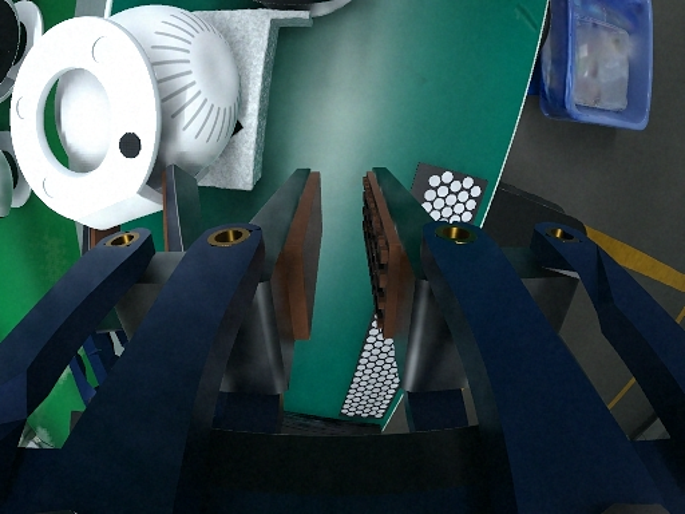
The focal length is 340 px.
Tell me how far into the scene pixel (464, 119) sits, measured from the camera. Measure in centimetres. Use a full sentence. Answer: Measured from the camera, pixel (464, 119) is 23.8cm away.
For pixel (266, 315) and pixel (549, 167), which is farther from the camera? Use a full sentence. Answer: Of pixel (266, 315) and pixel (549, 167), the one farther from the camera is pixel (549, 167).
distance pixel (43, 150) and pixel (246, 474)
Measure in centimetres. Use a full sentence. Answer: In the real scene, pixel (43, 150) and pixel (246, 474) are separated by 16.1cm, point to point.
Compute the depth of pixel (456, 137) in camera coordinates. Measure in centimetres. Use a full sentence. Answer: Relative to the camera, pixel (456, 137) sits at a depth of 24.5cm.
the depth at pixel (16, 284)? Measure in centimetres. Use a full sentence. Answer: Seen from the camera, pixel (16, 284) lies at a depth of 30.4cm.
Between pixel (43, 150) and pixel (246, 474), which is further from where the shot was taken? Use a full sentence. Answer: Looking at pixel (246, 474) and pixel (43, 150), the one further back is pixel (43, 150).
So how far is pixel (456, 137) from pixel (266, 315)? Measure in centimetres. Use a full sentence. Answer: Pixel (266, 315) lies at a distance from pixel (456, 137) of about 24.6cm.
